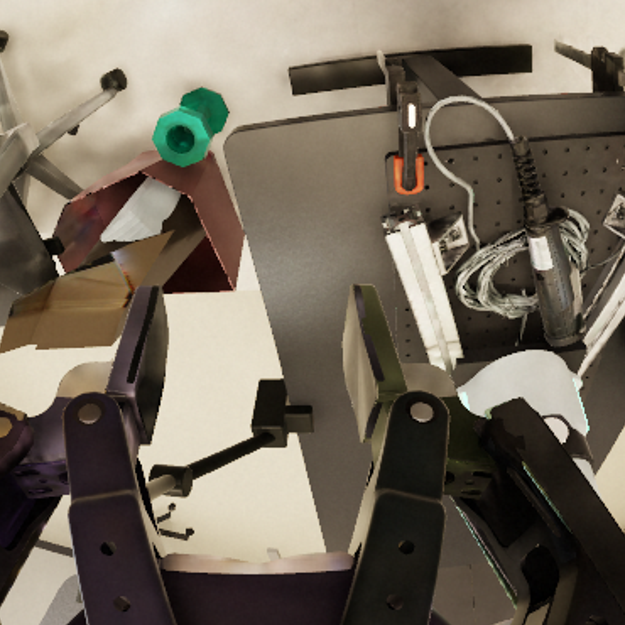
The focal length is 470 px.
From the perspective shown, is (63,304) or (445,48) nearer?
(63,304)

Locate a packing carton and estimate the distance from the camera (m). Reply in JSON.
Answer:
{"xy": [39, 315], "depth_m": 0.807}

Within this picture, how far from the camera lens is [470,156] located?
41.1 cm

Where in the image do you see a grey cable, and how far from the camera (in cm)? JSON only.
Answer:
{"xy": [483, 289], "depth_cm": 48.6}

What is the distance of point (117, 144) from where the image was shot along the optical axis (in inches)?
44.48

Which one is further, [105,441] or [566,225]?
[566,225]

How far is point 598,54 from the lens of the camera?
0.399 m

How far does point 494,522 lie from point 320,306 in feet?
1.525

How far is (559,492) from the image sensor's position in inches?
2.91

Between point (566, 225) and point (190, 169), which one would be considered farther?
point (190, 169)

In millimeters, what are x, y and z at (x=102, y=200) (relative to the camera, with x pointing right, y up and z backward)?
(-553, 287, -1110)

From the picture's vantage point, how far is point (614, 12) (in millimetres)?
840

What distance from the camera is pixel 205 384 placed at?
5.750 ft

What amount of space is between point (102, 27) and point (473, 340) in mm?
1090

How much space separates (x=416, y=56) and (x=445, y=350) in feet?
2.442

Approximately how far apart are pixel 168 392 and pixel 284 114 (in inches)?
47.88

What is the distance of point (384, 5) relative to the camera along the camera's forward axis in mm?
891

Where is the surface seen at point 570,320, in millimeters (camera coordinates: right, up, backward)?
(288, -18, -469)

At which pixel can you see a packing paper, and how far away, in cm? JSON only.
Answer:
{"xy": [149, 213], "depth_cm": 83.8}

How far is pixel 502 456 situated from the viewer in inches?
3.23
